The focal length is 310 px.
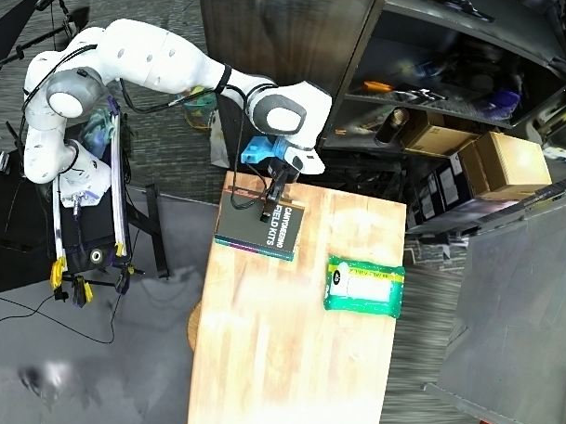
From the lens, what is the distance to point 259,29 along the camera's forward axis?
665 mm

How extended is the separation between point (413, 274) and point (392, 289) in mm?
1156

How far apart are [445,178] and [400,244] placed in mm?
625

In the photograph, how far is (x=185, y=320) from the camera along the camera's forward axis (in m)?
1.731

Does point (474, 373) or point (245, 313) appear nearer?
point (245, 313)

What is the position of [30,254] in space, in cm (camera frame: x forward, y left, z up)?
(91.1, 95.7, -14.3)

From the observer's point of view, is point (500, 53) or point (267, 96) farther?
point (500, 53)

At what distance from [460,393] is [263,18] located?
1879mm

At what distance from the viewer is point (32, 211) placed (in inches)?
37.52

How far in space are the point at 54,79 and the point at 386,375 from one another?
110.6cm

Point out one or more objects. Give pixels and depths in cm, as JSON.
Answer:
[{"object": "black flask", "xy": [383, 141], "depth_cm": 124.3}, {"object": "cardboard box", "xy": [516, 173], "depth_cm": 97.7}]

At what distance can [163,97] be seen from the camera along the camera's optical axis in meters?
2.097

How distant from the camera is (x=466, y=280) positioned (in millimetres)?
1698

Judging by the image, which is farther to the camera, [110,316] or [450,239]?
[450,239]

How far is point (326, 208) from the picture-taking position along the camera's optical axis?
963 millimetres

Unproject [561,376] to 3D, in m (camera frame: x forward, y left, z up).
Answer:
(0.738, -1.061, -0.624)

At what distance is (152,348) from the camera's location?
167.0 centimetres

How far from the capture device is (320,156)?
6.406ft
